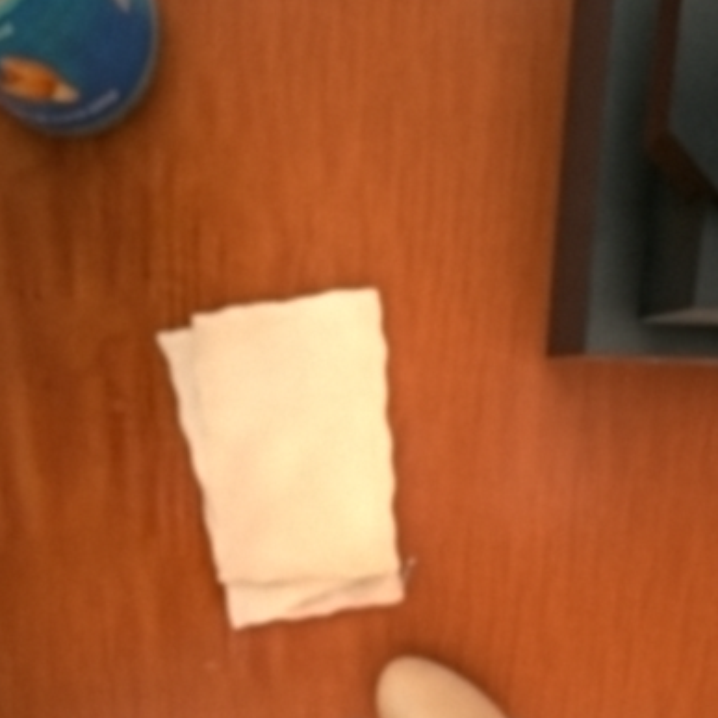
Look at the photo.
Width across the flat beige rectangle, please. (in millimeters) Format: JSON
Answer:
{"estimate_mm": 75}
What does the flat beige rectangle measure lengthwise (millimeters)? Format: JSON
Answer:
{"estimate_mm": 120}
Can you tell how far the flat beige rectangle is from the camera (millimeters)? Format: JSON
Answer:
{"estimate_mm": 159}
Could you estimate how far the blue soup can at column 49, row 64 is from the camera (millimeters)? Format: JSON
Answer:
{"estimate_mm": 119}
